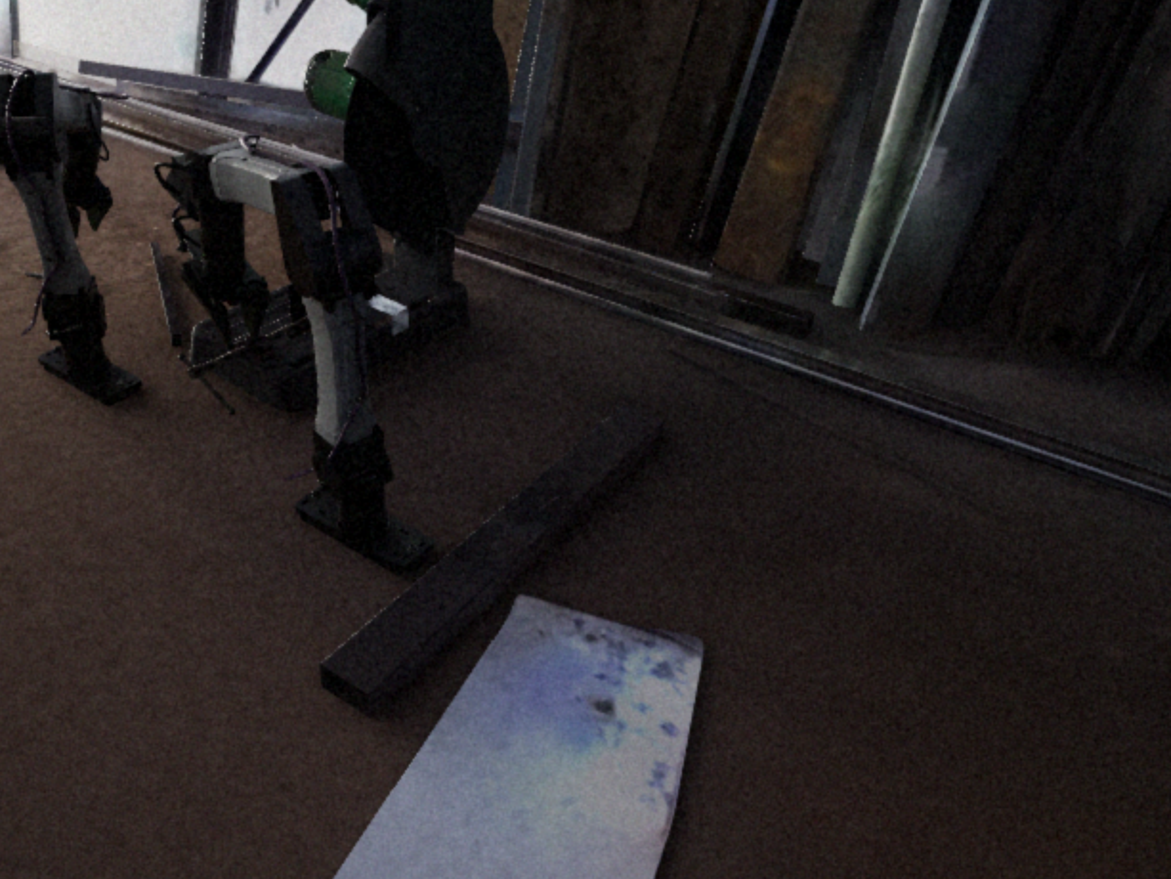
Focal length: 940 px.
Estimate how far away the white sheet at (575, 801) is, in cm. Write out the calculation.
Physical span: about 26.4 cm
Opposite edges: (431, 729), (664, 846)
Apparent span = sqrt((664 - 431)^2 + (846 - 729)^2) = 261 px
Distance from the camera = focal length * physical span / apparent span = 940 * 26.4 / 261 = 95.1 cm
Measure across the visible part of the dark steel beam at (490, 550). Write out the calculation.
Physical span: about 8.3 cm
Opposite edges: (473, 531), (515, 579)
Apparent span = sqrt((515 - 473)^2 + (579 - 531)^2) = 64 px
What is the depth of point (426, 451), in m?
1.423
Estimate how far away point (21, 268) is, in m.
1.892
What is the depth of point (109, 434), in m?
1.444
